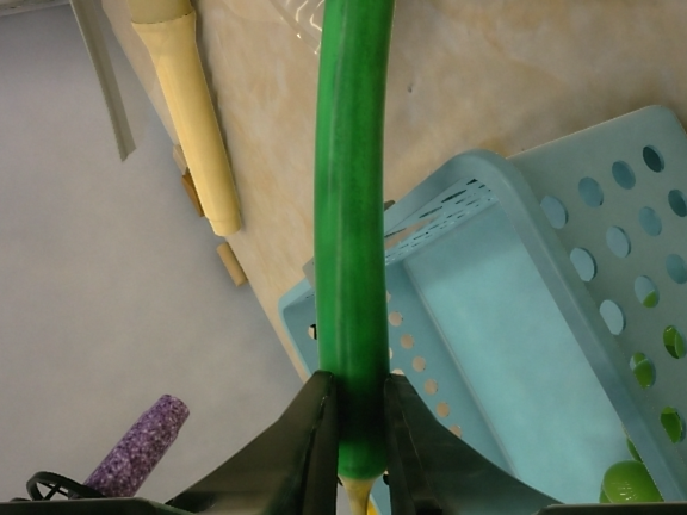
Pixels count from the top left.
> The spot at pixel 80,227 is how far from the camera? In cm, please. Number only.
64.2
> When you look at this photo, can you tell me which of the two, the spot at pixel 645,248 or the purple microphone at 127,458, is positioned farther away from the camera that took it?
purple microphone at 127,458
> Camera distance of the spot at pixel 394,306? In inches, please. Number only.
13.5
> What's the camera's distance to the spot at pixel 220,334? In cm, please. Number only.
65.5
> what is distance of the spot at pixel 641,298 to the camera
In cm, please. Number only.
21.7
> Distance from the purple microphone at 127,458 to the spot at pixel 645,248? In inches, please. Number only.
16.5
